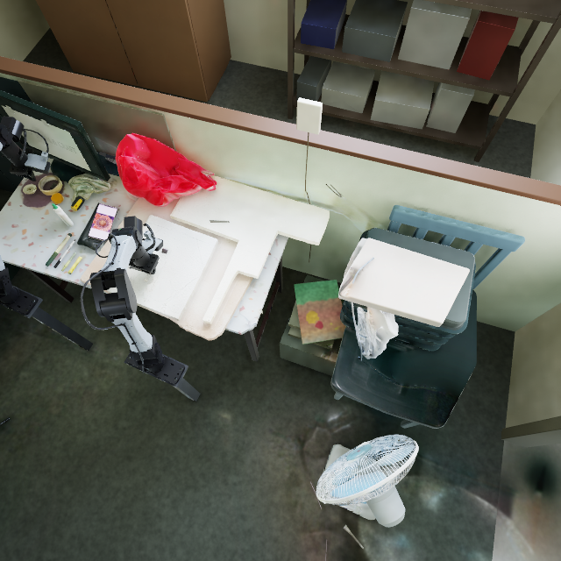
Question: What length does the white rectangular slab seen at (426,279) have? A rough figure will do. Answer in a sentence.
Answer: The span of the white rectangular slab seen at (426,279) along its longest direction is 0.4 metres.

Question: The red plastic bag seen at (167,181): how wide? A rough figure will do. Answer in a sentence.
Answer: Edge to edge, the red plastic bag seen at (167,181) spans 0.3 metres.

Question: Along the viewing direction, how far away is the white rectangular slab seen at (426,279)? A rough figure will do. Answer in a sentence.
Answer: The image puts the white rectangular slab seen at (426,279) at a depth of 1.4 metres.

